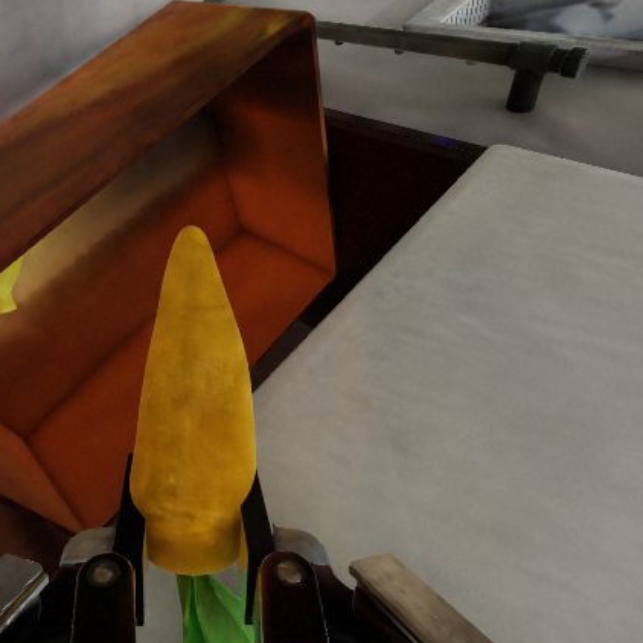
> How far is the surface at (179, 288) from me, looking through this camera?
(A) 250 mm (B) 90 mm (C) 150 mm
C
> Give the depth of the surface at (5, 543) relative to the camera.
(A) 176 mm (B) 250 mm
B
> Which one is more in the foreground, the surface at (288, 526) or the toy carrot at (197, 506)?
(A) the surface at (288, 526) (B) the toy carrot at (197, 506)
B
